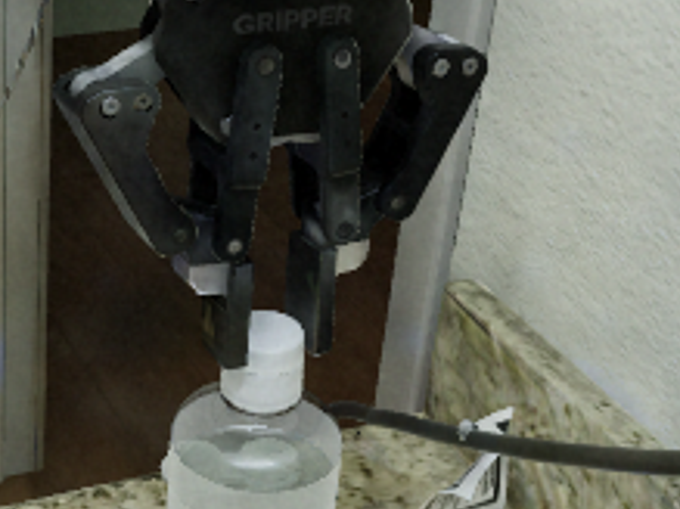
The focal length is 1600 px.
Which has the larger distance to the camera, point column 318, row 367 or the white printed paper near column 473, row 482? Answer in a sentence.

Point column 318, row 367 is further.

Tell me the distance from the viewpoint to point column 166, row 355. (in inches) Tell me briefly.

91.2 inches, roughly.

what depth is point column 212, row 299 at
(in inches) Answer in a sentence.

The camera is 19.9 inches from point column 212, row 299.

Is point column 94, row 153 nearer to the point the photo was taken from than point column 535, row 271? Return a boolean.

true

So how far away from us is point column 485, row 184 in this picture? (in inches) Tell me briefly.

Maybe 29.6 inches.

